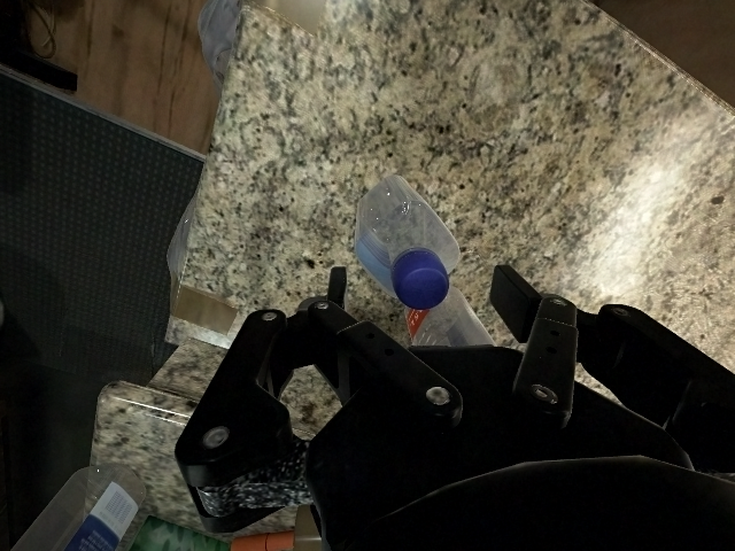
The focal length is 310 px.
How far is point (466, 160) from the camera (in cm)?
30.9
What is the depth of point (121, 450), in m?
0.308
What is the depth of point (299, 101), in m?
0.283
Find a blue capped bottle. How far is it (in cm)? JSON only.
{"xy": [389, 203], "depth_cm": 21.5}
